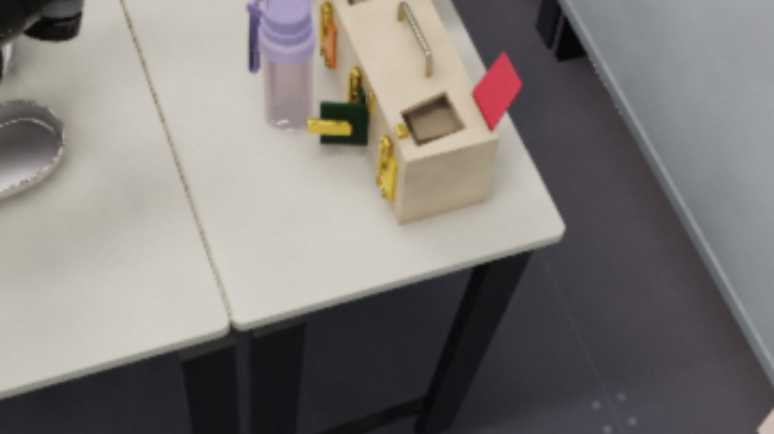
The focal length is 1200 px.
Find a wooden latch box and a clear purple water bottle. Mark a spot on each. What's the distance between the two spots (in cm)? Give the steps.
Wooden latch box: at (381, 9), depth ~ 137.9 cm
Clear purple water bottle: at (289, 80), depth ~ 134.1 cm
Difference across the image ~ 13.1 cm
Depth difference = 137.9 - 134.1 = 3.8 cm
Total distance = sqrt(difference across the image**2 + depth difference**2) = sqrt(13.1**2 + 3.8**2) = 13.6 cm
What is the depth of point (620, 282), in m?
2.253
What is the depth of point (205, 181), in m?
1.370
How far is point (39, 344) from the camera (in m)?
1.236
